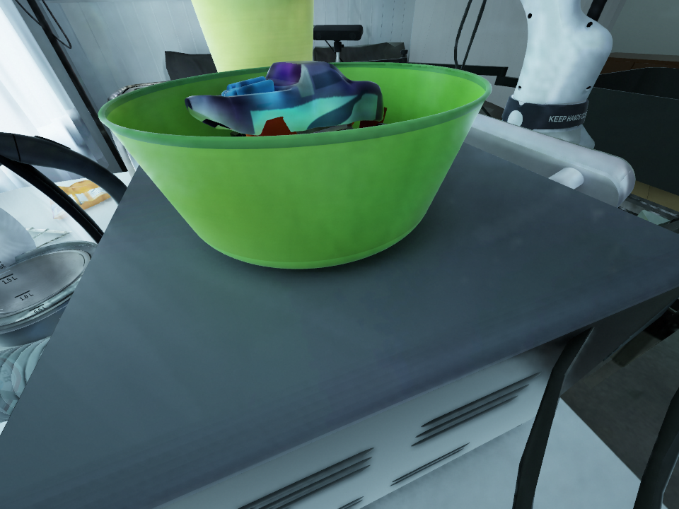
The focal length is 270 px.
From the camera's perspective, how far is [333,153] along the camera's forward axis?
0.051m

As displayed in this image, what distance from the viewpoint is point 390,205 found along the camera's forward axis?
0.225 ft

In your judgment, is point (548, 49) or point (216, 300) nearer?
point (216, 300)

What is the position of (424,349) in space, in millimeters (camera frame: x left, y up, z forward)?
(-20, -23, 66)

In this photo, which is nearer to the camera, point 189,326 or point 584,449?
point 189,326

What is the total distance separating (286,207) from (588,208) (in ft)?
0.409

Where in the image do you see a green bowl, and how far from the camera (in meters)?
(230, 184), 0.055 meters

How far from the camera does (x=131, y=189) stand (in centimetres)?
13.5

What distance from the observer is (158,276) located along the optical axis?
3.37 inches

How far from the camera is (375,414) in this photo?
6.3 centimetres

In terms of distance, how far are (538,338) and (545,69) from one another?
0.547 meters

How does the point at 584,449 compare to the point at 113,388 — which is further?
the point at 584,449

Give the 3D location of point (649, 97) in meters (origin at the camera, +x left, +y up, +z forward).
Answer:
(-0.640, 0.326, 0.581)

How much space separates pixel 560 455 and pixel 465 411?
0.676 ft

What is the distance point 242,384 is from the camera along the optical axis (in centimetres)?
5.9

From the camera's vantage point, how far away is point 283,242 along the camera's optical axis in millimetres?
70

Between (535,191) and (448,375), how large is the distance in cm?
10.2

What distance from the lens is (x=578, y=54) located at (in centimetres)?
40.7
